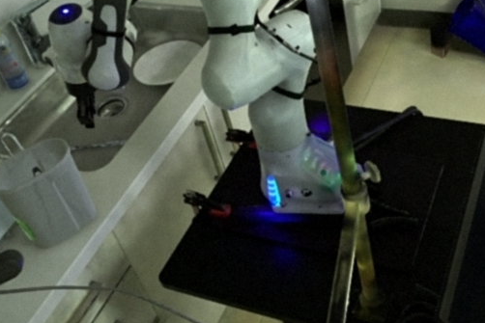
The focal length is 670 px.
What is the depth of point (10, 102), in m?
1.891
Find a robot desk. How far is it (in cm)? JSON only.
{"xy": [358, 284], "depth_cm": 127.4}
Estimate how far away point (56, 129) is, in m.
1.986
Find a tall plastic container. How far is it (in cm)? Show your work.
Pixel: (63, 206)
Edges: (20, 151), (69, 237)
Size in the image = √((69 − 20)² + (237 − 151)²) = 99 px
Actual size ≈ 21.6 cm
Distance = focal length × actual size ÷ size in the image = 670 × 21.6 ÷ 99 = 146.2 cm
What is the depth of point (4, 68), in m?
1.888
